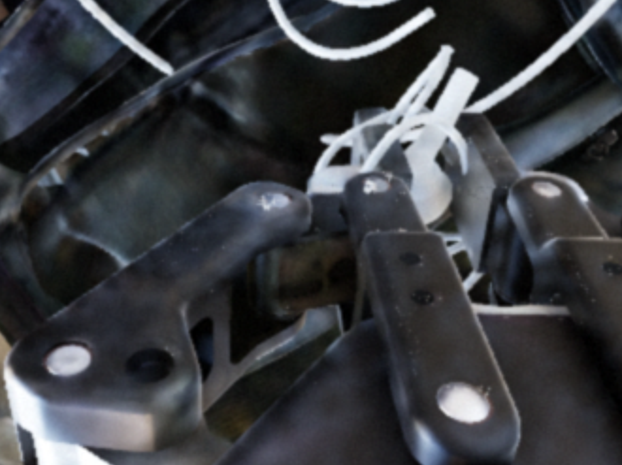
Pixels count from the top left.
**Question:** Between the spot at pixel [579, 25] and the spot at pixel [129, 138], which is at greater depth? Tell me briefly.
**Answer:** The spot at pixel [129, 138].

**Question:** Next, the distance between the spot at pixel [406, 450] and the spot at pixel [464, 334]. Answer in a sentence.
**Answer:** The distance is about 1.6 cm.

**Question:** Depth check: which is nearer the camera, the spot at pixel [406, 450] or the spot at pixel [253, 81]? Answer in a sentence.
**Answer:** The closer one is the spot at pixel [406, 450].

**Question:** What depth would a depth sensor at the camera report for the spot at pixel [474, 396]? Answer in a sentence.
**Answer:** It's roughly 7.8 cm from the lens.

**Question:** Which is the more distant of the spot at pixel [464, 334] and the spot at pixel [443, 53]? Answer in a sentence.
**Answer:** It would be the spot at pixel [443, 53].

